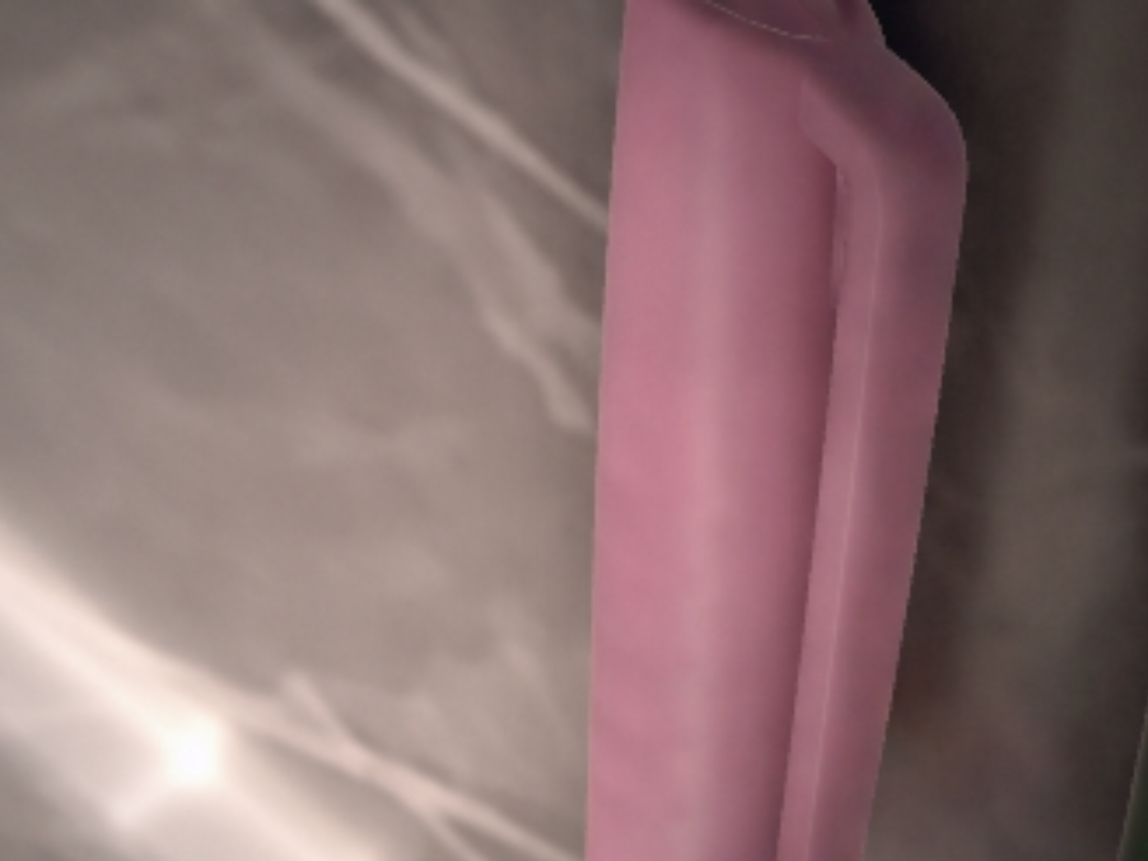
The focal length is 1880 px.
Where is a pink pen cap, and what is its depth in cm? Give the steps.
Pixel: (733, 733)
Endpoints: (595, 485), (923, 505)
Span in pixels = sqrt((923 - 595)^2 + (505 - 485)^2) = 329 px
True span: about 1.7 cm
Distance from the camera = focal length * true span / span in pixels = 1880 * 1.7 / 329 = 9.7 cm
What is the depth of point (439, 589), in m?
0.111
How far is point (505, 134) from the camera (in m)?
0.097
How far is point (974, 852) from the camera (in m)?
0.124
